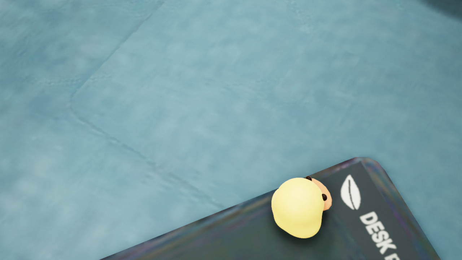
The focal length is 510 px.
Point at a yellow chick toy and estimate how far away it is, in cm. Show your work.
Location: (298, 210)
Edge pixels: (286, 231), (313, 178)
Span in pixels = √((313 − 286)² + (231 − 178)²) = 59 px
Physical span ≈ 3.7 cm
Depth = focal length × physical span ÷ span in pixels = 510 × 3.7 ÷ 59 = 32.0 cm
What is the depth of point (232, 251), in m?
0.32
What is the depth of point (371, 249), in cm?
31.4
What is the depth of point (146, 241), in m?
0.33
